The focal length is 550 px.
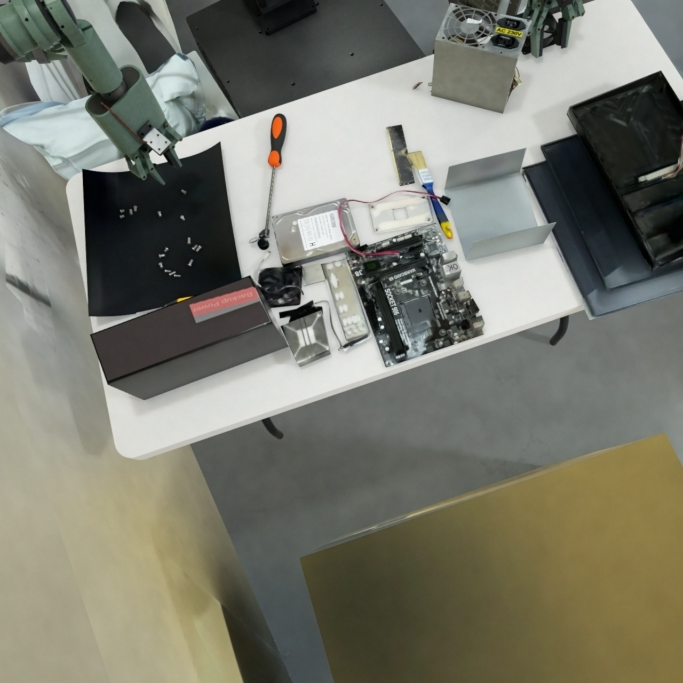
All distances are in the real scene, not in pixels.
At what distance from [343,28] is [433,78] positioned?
69.1 cm

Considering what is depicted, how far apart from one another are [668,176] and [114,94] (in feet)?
2.973

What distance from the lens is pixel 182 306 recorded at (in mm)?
860

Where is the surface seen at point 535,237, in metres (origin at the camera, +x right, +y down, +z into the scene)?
(0.334, -0.179, 0.946)

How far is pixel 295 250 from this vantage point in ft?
3.281

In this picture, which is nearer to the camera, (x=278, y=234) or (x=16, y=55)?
(x=16, y=55)

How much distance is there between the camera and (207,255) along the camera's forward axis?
1033 millimetres

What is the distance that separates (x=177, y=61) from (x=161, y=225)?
0.481 metres

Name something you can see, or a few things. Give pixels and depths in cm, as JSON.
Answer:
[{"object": "grey metal cover", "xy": [490, 192], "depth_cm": 101.7}, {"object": "black motherboard", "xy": [412, 300], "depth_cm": 96.4}, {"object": "white cooler backplate", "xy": [380, 210], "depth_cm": 102.6}]

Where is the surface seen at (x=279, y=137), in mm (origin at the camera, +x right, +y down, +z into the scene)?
(-121, -395, 1067)

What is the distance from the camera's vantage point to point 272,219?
102.3 cm

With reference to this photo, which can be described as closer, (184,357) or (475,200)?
(184,357)

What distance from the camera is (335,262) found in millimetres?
1005

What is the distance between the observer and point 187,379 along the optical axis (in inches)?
36.94

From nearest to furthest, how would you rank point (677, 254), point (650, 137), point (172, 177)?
point (677, 254), point (650, 137), point (172, 177)

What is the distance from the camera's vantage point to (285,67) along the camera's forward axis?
156.3 cm

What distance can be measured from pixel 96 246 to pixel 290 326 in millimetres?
410

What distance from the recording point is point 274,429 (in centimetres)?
152.2
